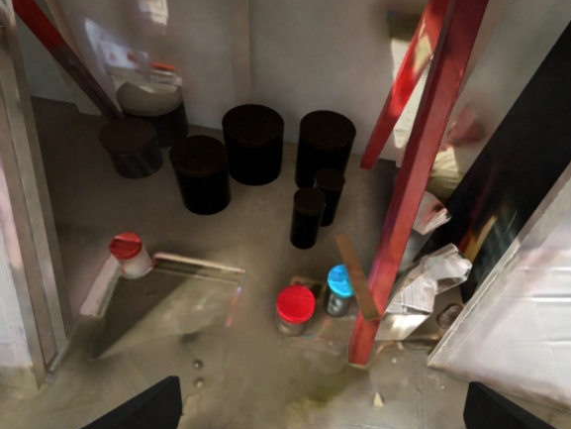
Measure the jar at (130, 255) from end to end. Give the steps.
True size ≈ 12.4 cm
Edges: (119, 234), (140, 274)
Size in pixels = √((140 − 119)² + (274 − 234)²) = 45 px
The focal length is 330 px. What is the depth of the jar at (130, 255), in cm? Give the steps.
Depth = focal length × true size / size in pixels = 330 × 12.4 / 45 = 90.9 cm
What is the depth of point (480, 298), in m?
0.702
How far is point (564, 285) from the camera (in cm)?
64.2
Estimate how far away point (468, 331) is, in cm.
76.3
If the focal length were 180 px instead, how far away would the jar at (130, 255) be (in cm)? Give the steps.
Depth = focal length × true size / size in pixels = 180 × 12.4 / 45 = 49.6 cm
